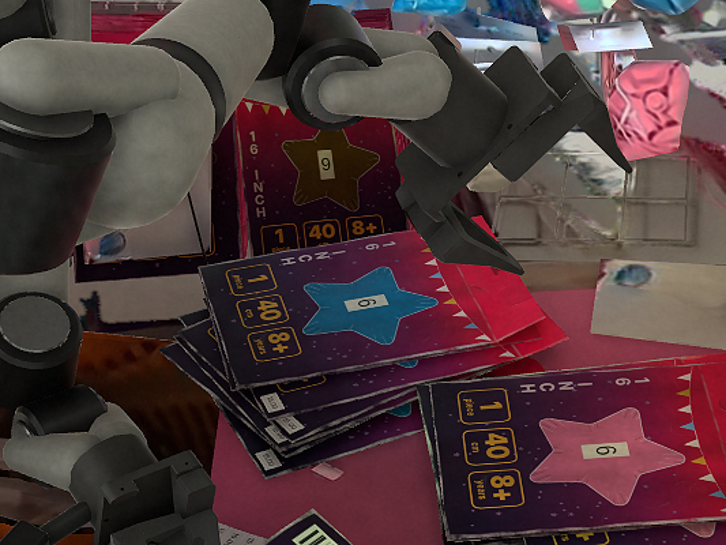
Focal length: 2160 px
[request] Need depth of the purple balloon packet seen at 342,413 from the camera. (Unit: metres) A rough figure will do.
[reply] 1.5 m
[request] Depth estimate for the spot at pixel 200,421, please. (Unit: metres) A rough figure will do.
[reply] 2.2 m
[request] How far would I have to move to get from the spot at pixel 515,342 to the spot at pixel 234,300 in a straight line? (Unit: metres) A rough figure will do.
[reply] 0.2 m
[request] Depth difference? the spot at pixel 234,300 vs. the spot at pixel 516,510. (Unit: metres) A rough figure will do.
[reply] 0.2 m
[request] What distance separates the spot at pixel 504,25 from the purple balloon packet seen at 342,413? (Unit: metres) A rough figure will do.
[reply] 0.6 m
